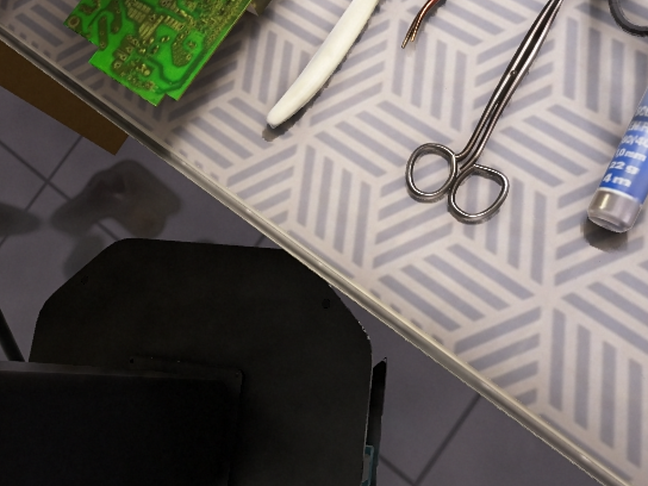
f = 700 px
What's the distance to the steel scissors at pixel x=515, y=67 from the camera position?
38.6 cm.
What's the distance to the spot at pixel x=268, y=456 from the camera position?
93.2 cm.
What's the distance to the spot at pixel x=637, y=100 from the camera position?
37.1 cm.
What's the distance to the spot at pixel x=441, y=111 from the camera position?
39.6 cm.
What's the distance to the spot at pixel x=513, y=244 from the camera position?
37.2 cm.
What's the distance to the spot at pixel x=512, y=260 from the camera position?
37.0 cm.
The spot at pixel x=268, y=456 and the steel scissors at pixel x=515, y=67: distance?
68.8 cm.
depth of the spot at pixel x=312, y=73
40.8 cm.
